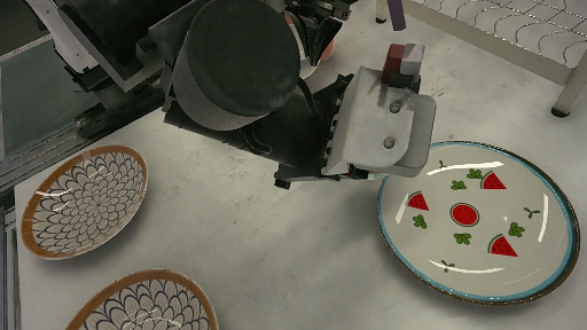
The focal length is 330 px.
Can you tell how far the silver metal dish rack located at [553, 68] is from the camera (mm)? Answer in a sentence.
Looking through the camera, the silver metal dish rack located at [553, 68] is about 449 millimetres away.
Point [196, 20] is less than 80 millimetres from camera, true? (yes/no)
No.
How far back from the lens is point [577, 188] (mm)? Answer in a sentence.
Along the camera's viewing axis, point [577, 188] is 414 millimetres out.
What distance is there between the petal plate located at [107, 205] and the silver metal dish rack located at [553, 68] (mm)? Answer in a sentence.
The silver metal dish rack located at [553, 68] lies at a distance from the petal plate located at [107, 205] of about 692 millimetres.
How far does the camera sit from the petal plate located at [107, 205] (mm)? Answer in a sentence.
From where the picture was taken, the petal plate located at [107, 205] is about 532 millimetres away.
